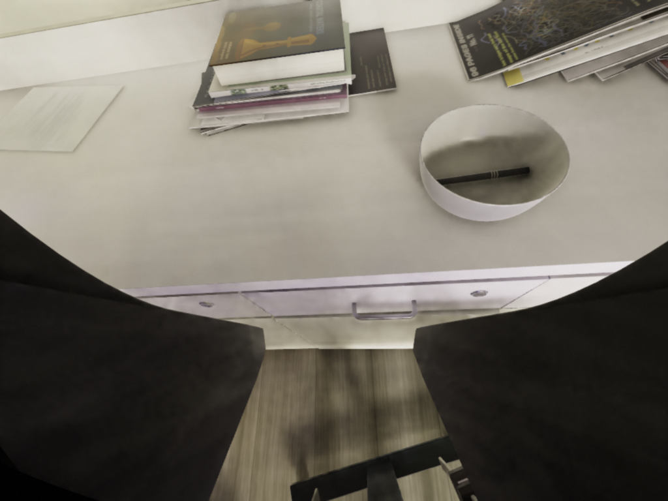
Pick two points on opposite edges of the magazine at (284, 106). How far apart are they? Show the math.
Actual size ≈ 26.9 cm
Edge pixels: (197, 114), (339, 102)
Size in the image = √((339 − 197)² + (114 − 102)²) = 143 px
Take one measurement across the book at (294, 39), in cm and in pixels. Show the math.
Actual size ≈ 23.6 cm
Edge pixels: (214, 49), (343, 34)
Size in the image = √((343 − 214)² + (49 − 34)²) = 130 px
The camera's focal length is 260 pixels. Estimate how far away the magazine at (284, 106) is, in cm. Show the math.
Depth = focal length × actual size ÷ size in the image = 260 × 26.9 ÷ 143 = 48.9 cm
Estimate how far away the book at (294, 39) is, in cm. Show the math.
Depth = focal length × actual size ÷ size in the image = 260 × 23.6 ÷ 130 = 47.2 cm
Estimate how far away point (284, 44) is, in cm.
46.6
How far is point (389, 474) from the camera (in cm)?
72.8
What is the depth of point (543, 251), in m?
0.332
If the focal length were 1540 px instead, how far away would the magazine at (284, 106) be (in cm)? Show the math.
Depth = focal length × actual size ÷ size in the image = 1540 × 26.9 ÷ 143 = 289.7 cm
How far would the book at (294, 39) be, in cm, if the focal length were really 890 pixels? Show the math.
Depth = focal length × actual size ÷ size in the image = 890 × 23.6 ÷ 130 = 161.6 cm
